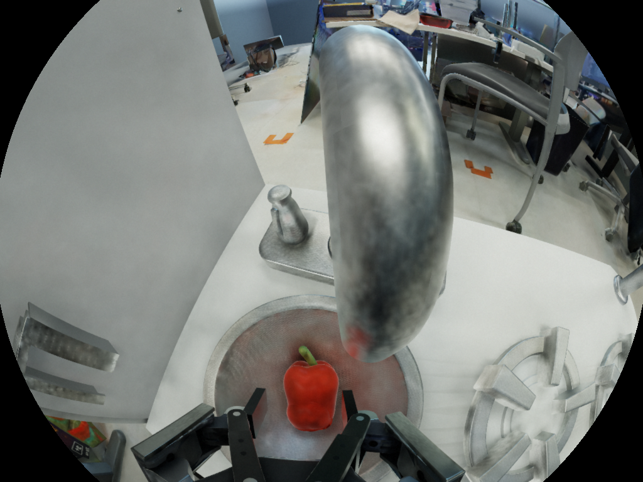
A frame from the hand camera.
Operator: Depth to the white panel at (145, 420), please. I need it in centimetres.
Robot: Roughly 11.5 centimetres from the viewpoint.
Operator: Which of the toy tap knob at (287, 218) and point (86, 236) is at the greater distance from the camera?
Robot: The toy tap knob at (287, 218).
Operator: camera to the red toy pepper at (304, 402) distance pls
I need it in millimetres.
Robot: 143 millimetres from the camera.
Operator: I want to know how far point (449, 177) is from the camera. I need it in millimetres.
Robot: About 25 millimetres.
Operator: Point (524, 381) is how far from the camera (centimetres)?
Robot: Its depth is about 10.0 centimetres.
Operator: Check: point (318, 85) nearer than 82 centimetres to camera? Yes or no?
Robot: No.
